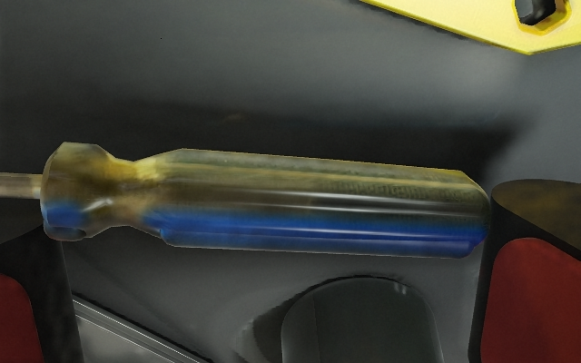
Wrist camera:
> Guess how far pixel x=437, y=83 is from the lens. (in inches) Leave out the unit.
4.5
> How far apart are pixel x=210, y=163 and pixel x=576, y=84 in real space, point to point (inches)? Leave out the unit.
3.8
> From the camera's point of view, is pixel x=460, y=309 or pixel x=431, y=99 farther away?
pixel x=460, y=309
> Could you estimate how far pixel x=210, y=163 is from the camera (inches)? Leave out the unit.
3.0
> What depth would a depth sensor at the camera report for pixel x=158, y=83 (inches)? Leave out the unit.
4.5
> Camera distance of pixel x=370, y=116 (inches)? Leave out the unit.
4.7
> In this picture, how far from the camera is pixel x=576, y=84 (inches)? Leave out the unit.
4.6
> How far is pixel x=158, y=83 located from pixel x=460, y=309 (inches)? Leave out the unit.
4.8
